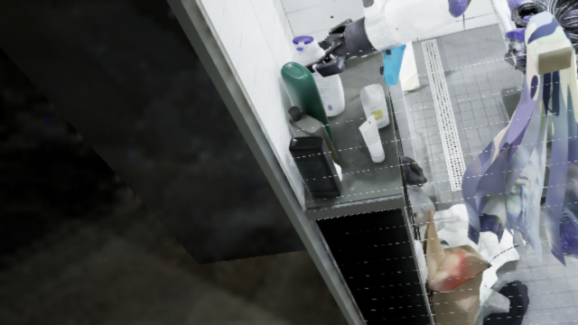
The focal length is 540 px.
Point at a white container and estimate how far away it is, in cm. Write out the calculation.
Pixel: (374, 102)
Opposite edges: (364, 109), (386, 103)
Size in the image = √((386 − 364)² + (109 − 103)²) = 23 px
Actual size ≈ 5.0 cm
Depth = focal length × actual size / size in the image = 540 × 5.0 / 23 = 117.4 cm
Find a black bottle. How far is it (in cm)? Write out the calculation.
Pixel: (317, 163)
Opposite edges: (299, 173), (332, 160)
Size in the image = √((332 − 299)² + (173 − 160)²) = 35 px
Actual size ≈ 7.3 cm
Depth = focal length × actual size / size in the image = 540 × 7.3 / 35 = 112.6 cm
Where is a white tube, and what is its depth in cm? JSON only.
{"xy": [368, 134], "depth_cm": 110.0}
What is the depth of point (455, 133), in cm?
231.1
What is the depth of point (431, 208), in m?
1.66
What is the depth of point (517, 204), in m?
1.37
